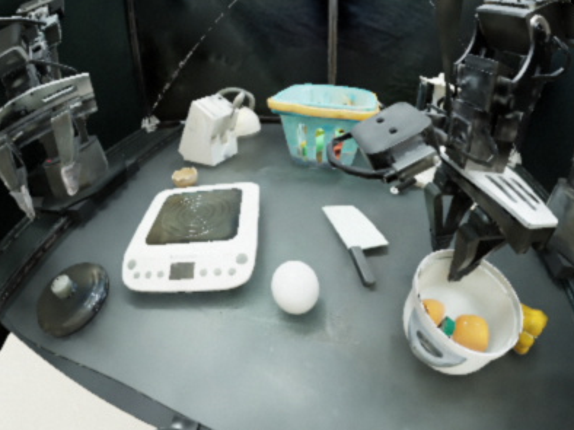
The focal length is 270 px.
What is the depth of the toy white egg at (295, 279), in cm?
24.4
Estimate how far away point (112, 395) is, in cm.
18.6
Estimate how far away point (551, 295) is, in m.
0.235
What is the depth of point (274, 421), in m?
0.178
